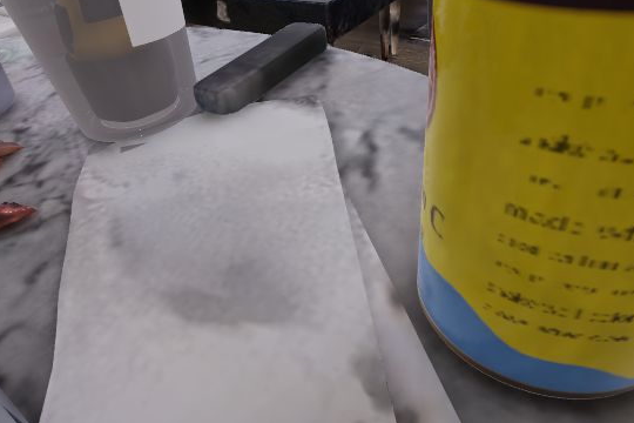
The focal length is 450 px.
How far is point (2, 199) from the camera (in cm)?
26.4
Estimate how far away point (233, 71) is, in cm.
30.9
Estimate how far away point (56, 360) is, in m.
0.165
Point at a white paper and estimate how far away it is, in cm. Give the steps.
Location: (204, 283)
Endpoints: (55, 346), (362, 282)
Size in pixels = sqrt((362 - 55)^2 + (346 - 282)^2) = 314 px
Real size ≈ 12.0 cm
Depth = focal length * real size / size in pixels = 450 * 12.0 / 314 = 17.2 cm
